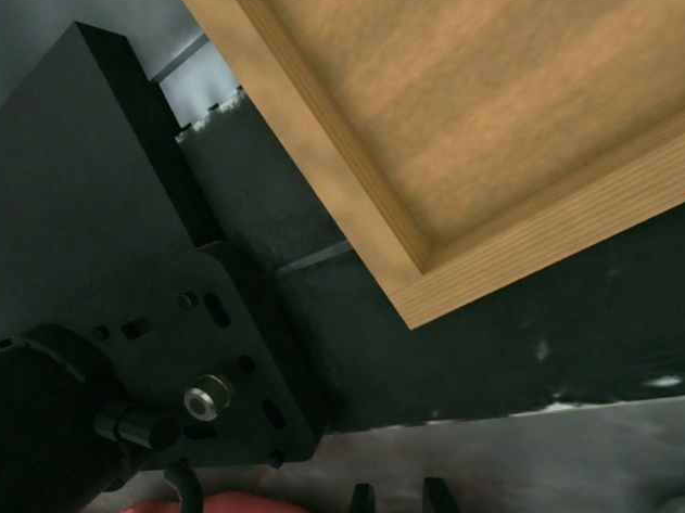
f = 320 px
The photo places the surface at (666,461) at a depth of 0.079 meters.
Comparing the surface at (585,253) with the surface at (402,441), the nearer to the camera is the surface at (585,253).
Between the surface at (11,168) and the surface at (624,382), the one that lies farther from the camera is the surface at (11,168).
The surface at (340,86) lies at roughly 0.068 meters from the camera.
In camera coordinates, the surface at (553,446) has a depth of 0.090 meters.
